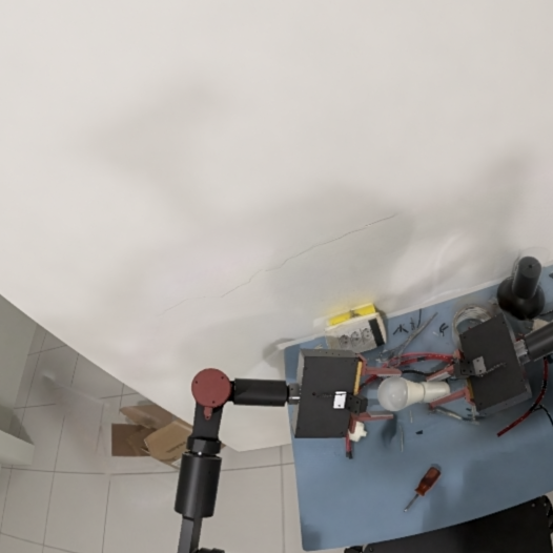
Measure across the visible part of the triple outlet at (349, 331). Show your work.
Physical size ≈ 12.0 cm
Endpoints: (325, 339), (382, 322)
Apparent size = √((382 - 325)² + (339 - 322)²) = 59 px
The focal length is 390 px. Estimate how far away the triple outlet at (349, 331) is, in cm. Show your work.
Distance = focal length × physical size / apparent size = 390 × 12.0 / 59 = 79.3 cm
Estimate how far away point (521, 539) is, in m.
0.658
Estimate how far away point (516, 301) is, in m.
0.624
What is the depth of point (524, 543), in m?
0.650
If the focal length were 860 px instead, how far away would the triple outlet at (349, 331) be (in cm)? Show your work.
Distance = focal length × physical size / apparent size = 860 × 12.0 / 59 = 174.9 cm
